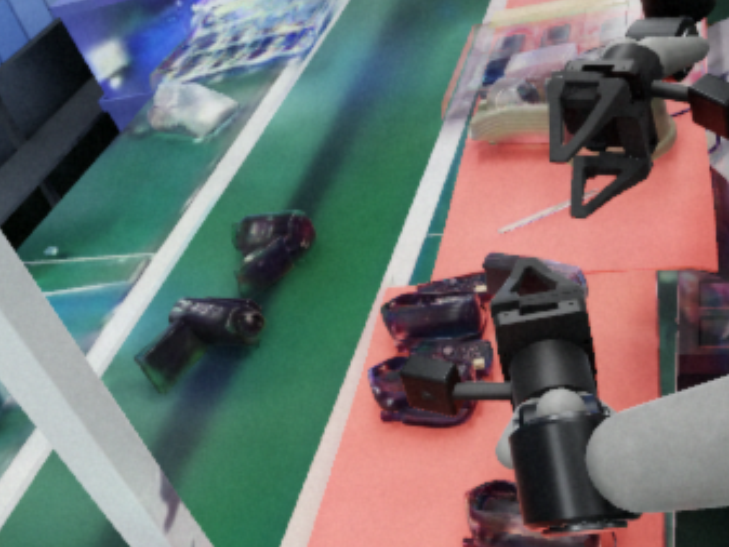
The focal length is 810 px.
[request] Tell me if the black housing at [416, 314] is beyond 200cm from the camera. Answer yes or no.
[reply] No.
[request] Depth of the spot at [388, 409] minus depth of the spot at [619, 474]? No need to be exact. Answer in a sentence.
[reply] Relative to the camera, the spot at [388, 409] is deeper than the spot at [619, 474] by 42cm.
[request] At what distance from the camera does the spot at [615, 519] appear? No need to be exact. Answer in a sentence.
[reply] The estimated depth of the spot at [615, 519] from the camera is 43cm.
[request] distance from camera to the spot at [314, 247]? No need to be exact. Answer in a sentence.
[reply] From the look of it, the spot at [314, 247] is 115cm from the camera.
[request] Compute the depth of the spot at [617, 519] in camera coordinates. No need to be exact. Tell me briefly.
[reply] The spot at [617, 519] sits 44cm from the camera.
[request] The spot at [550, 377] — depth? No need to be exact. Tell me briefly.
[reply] The depth of the spot at [550, 377] is 58cm.
